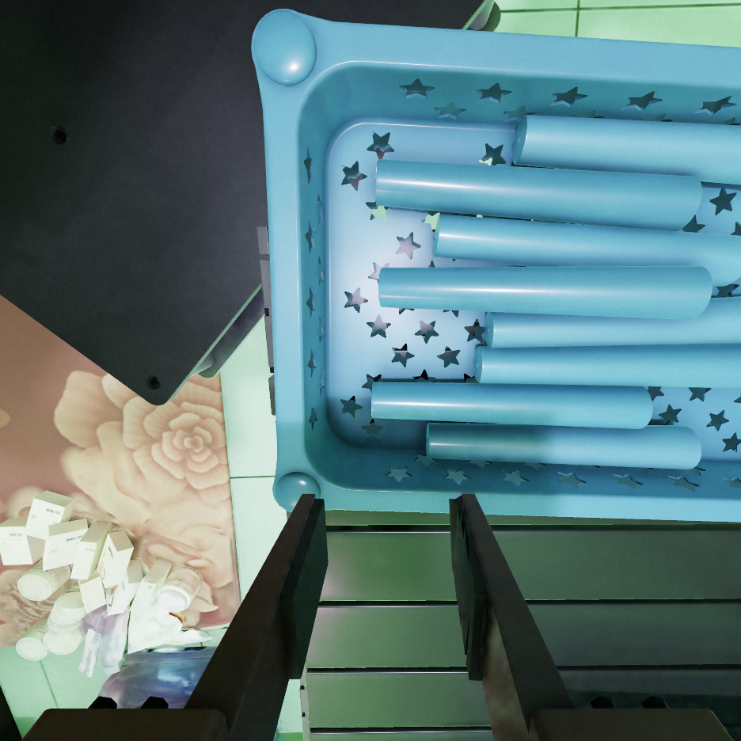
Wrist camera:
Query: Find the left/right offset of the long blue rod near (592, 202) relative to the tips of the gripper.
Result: Right: 8.2 cm
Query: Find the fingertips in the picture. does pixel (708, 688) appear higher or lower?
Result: Lower
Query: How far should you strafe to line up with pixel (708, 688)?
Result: Right: 23.6 cm
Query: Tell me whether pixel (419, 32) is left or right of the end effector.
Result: Right
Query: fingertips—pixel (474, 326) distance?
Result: 12.1 cm
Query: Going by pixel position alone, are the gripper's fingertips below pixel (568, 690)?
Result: No
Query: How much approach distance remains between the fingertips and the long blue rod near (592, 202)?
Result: 6.1 cm
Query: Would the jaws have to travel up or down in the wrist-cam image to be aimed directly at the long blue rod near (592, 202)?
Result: Up
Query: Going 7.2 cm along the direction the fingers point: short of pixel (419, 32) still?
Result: No
